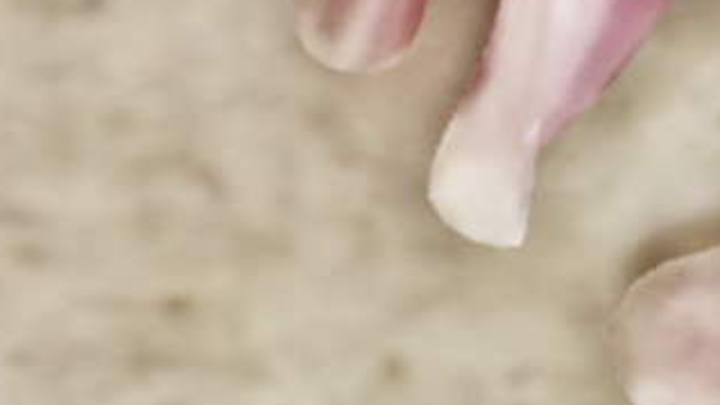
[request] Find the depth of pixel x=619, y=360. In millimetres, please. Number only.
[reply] 149
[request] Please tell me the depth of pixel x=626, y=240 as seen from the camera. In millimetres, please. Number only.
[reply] 149
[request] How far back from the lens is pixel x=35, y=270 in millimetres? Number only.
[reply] 148
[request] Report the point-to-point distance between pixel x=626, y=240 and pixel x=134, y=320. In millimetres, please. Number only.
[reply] 36
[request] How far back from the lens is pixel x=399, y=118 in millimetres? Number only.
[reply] 143
